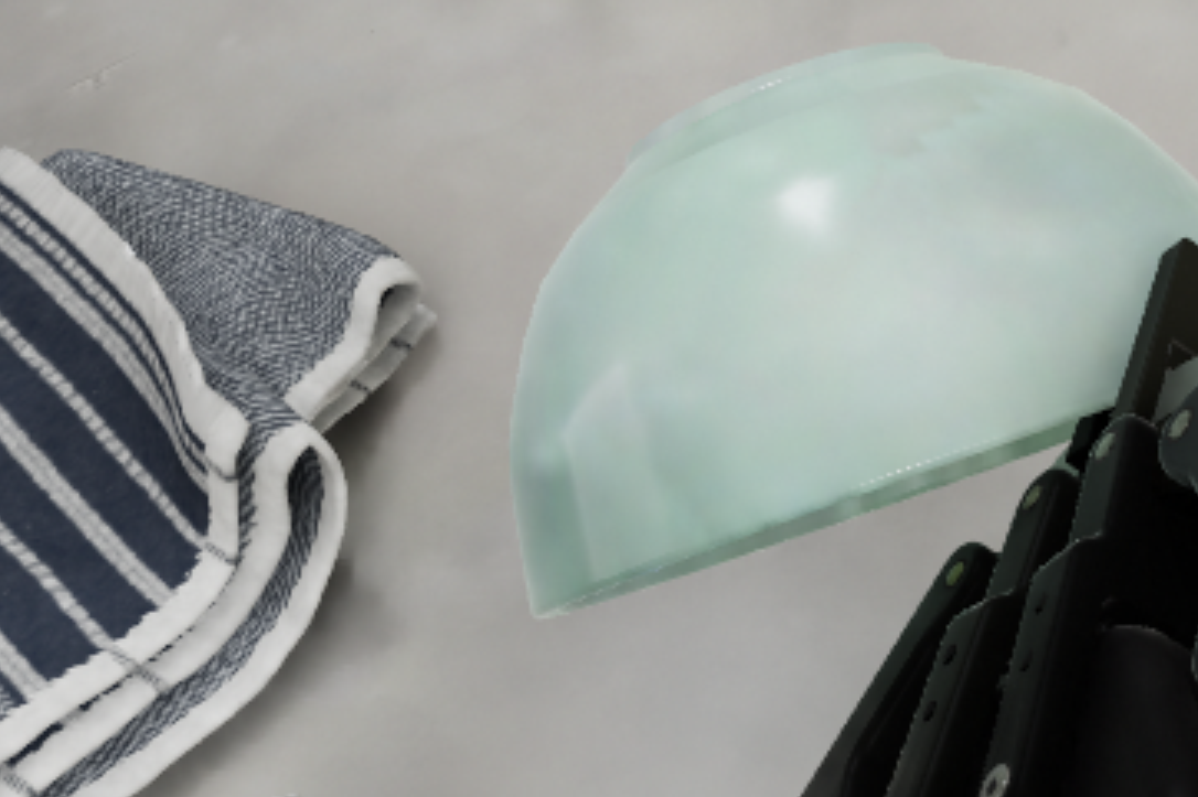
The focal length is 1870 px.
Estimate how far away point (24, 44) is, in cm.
73.4
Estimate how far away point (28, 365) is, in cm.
54.8
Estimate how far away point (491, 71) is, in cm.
66.5
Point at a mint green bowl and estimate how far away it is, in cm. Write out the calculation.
Pixel: (838, 216)
Opposite edges: (513, 400), (1180, 165)
Size in pixels = sqrt((1180 - 513)**2 + (400 - 165)**2) = 707 px
Actual size ~ 11.8 cm
Distance = focal length * actual size / size in pixels = 1870 * 11.8 / 707 = 31.2 cm
